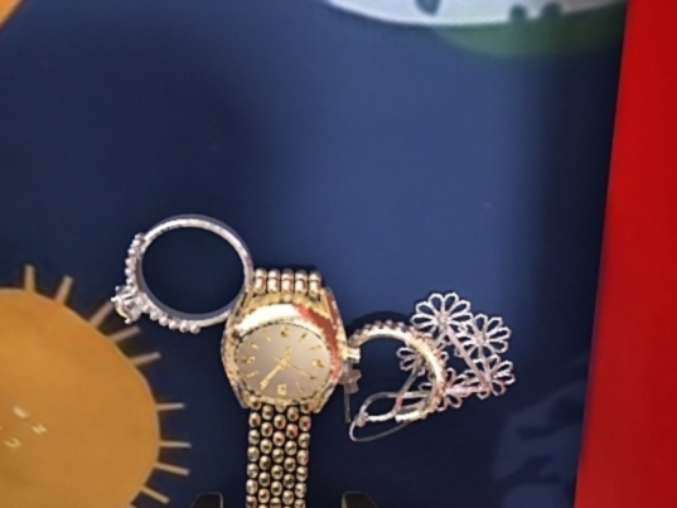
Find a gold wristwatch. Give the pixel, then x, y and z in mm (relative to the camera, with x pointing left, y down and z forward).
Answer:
[300, 338], at (6, 14, 100)

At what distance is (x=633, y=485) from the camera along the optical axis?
10.6cm

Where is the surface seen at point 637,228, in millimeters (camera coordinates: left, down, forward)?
(-41, -4, 95)

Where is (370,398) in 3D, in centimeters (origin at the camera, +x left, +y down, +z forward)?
(-0.5, 2.6, 11.3)

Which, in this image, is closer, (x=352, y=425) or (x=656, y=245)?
(x=656, y=245)

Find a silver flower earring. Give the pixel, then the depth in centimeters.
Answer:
(480, 342), 11.1 centimeters

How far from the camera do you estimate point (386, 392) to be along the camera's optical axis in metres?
0.113

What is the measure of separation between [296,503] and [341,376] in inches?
0.98

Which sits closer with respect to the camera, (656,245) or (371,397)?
(656,245)

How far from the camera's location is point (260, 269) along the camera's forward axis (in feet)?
0.330

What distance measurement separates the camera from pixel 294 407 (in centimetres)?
10.9

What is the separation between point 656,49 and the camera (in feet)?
0.279

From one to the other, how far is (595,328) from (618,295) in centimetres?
1.1

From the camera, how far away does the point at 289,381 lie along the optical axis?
104 mm

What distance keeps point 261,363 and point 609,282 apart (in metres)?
0.057

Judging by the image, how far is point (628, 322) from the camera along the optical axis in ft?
0.331

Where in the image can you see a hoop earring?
(440, 381)

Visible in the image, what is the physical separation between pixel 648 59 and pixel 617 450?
0.203 feet

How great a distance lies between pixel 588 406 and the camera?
119 millimetres

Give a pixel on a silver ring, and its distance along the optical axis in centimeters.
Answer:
[139,300], 9.9 centimeters
